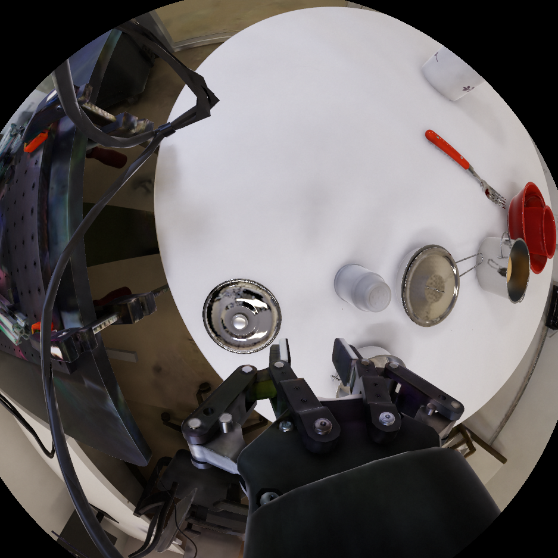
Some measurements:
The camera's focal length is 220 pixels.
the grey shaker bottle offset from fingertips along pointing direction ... 0.02 m
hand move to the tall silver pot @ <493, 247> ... 0.29 m right, then 0.11 m up, then 0.05 m forward
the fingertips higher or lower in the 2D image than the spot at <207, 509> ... higher
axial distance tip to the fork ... 0.07 m
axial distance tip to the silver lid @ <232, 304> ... 0.08 m
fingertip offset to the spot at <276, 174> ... 0.03 m left, then 0.16 m up, then 0.08 m forward
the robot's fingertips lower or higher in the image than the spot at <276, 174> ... lower
